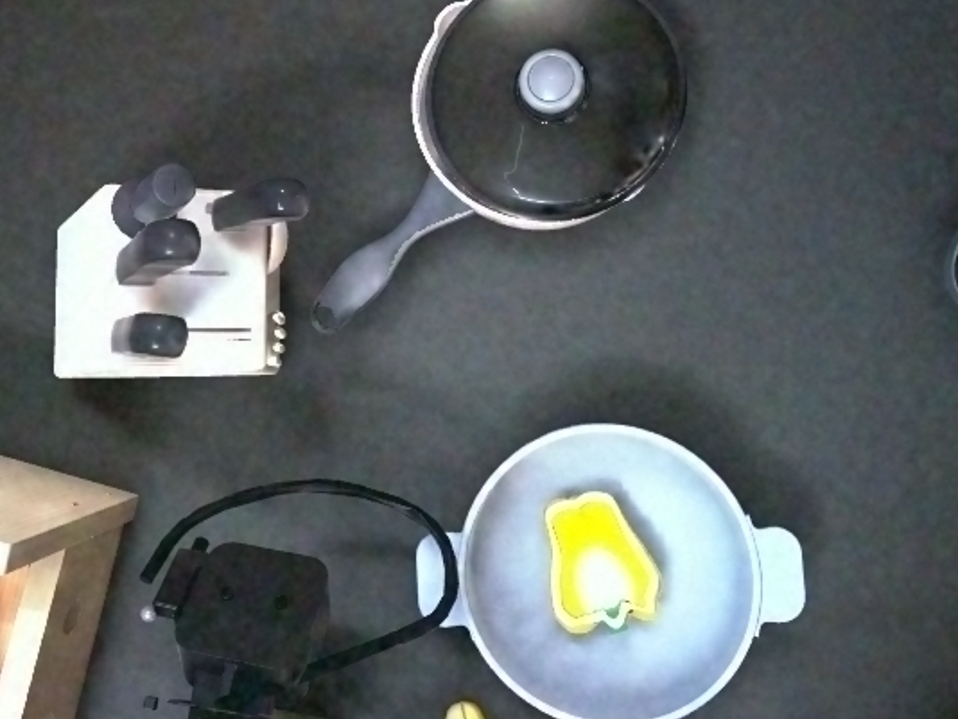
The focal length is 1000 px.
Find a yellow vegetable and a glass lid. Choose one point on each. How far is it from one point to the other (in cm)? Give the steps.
Yellow vegetable: pixel (582, 572), depth ≈ 43.4 cm
Glass lid: pixel (589, 99), depth ≈ 43.4 cm
Gap in the image plane ≈ 20.7 cm
Depth gap = 43.4 − 43.4 = 0.0 cm
Distance = √(gap in the image plane² + depth gap²) = √(20.7² + 0.0²) = 20.7 cm
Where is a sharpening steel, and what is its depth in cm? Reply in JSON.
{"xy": [169, 183], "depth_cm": 32.4}
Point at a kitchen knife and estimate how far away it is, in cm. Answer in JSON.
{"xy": [151, 262], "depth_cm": 32.8}
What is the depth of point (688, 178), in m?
0.474
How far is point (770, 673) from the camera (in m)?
0.446
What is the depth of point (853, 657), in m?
0.442
